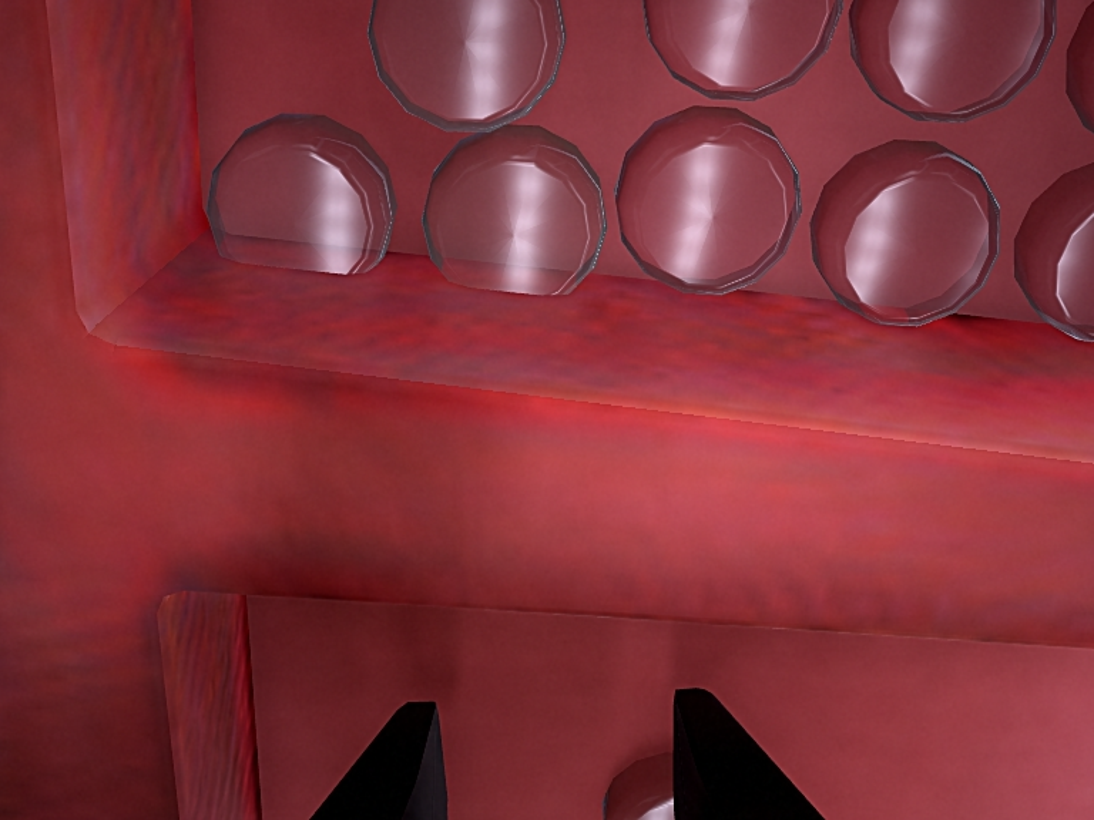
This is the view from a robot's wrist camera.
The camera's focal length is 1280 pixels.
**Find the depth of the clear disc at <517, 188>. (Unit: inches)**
3.8 in.

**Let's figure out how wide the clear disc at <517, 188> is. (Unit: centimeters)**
1.4 cm.

